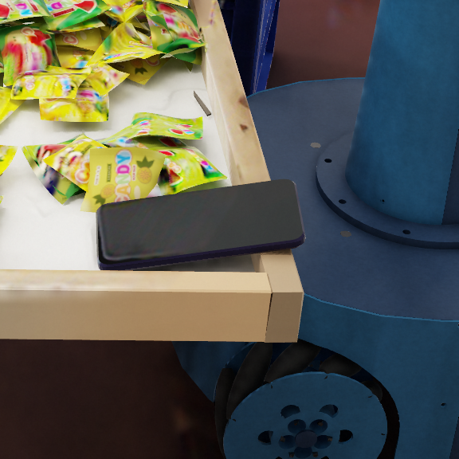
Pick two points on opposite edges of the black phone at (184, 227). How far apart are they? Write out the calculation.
Actual size: about 15.2 cm
Edge pixels: (96, 240), (301, 211)
Size in pixels = sqrt((301 - 96)^2 + (240 - 211)^2) = 207 px
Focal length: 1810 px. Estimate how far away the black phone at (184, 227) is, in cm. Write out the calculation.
Depth = focal length * actual size / size in pixels = 1810 * 15.2 / 207 = 132.9 cm
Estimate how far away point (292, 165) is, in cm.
216.9
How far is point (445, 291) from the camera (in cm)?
197.3
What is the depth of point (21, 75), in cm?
151.4
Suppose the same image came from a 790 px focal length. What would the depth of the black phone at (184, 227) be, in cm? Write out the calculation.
Depth = focal length * actual size / size in pixels = 790 * 15.2 / 207 = 58.0 cm
